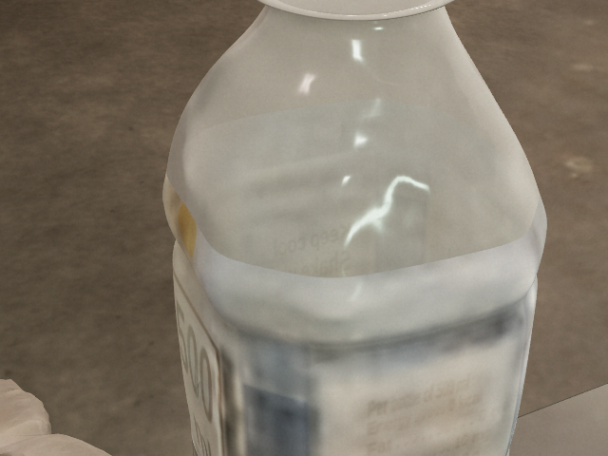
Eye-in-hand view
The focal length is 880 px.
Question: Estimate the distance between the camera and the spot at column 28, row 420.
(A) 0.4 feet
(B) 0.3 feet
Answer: A

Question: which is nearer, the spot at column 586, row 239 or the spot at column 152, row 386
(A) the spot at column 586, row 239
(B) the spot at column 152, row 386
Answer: B

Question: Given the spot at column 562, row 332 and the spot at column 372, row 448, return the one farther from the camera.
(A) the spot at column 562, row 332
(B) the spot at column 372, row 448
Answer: A

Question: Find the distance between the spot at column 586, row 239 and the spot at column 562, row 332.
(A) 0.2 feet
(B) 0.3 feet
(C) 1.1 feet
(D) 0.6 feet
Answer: C

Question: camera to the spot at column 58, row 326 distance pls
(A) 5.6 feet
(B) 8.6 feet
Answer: A

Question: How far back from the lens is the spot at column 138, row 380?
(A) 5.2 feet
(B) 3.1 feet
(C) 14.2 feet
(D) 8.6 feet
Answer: A

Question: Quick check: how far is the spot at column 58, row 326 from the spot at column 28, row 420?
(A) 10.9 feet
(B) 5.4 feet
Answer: B

